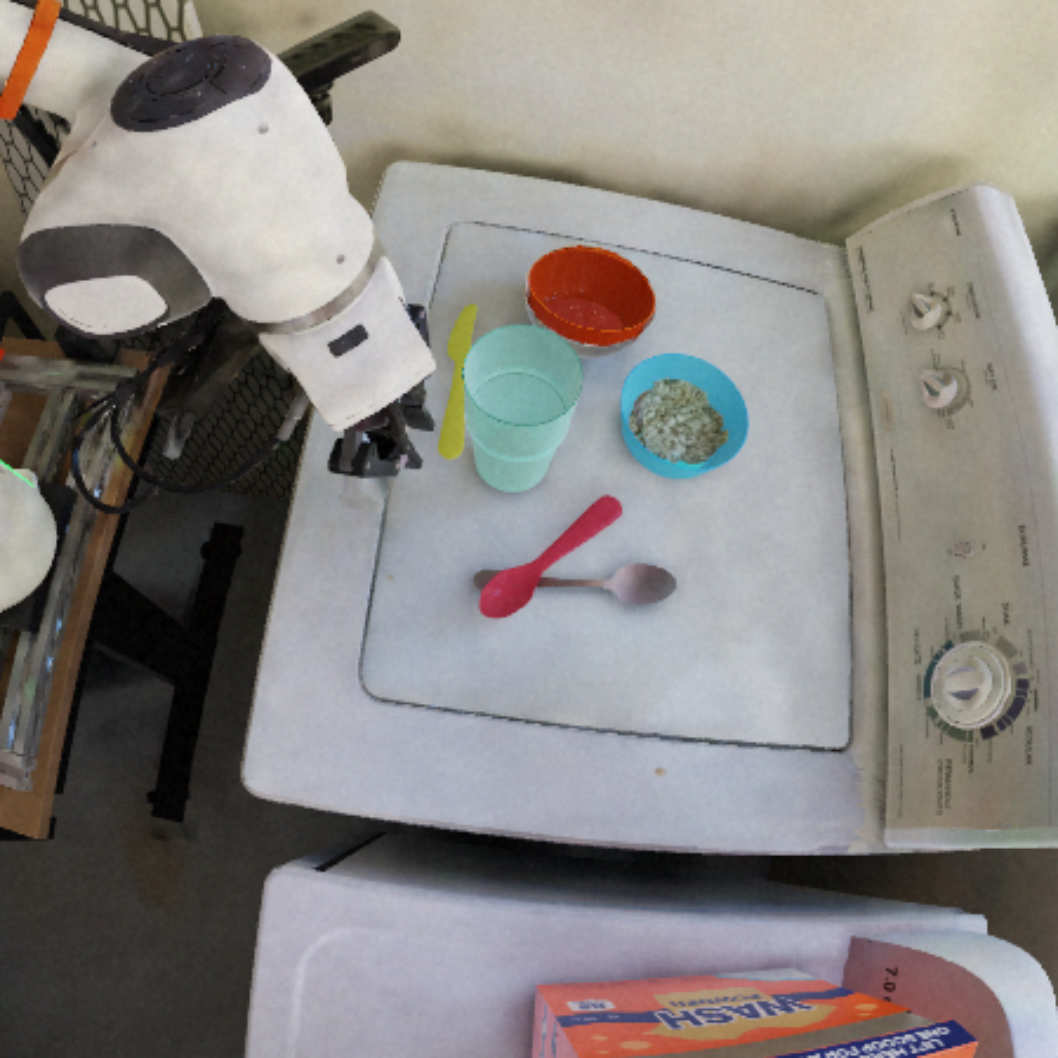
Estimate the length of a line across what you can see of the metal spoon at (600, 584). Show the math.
True size ≈ 11.6 cm
Edges: (537, 584), (676, 584)
Size in pixels = 676 − 537 = 139 px
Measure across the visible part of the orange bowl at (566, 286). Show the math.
True size ≈ 11.7 cm
Edges: (530, 296), (654, 296)
Size in pixels = 654 − 530 = 124 px
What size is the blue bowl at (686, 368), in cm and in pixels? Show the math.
True size ≈ 11.7 cm
Edges: (622, 415), (748, 415)
Size in pixels = 748 − 622 = 126 px
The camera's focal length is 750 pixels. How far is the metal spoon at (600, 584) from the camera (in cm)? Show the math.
Depth = focal length × true size ÷ size in pixels = 750 × 11.6 ÷ 139 = 62.6 cm
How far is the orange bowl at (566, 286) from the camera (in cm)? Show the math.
Depth = focal length × true size ÷ size in pixels = 750 × 11.7 ÷ 124 = 70.8 cm
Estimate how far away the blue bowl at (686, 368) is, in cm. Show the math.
Depth = focal length × true size ÷ size in pixels = 750 × 11.7 ÷ 126 = 69.6 cm
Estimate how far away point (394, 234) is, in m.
0.74
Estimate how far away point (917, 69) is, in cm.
60.2
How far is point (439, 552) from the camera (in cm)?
62.5
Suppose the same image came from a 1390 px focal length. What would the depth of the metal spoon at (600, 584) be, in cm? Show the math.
Depth = focal length × true size ÷ size in pixels = 1390 × 11.6 ÷ 139 = 116.0 cm
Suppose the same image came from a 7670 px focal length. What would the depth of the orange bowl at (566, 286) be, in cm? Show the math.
Depth = focal length × true size ÷ size in pixels = 7670 × 11.7 ÷ 124 = 723.7 cm
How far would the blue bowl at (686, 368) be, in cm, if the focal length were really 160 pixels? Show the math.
Depth = focal length × true size ÷ size in pixels = 160 × 11.7 ÷ 126 = 14.9 cm
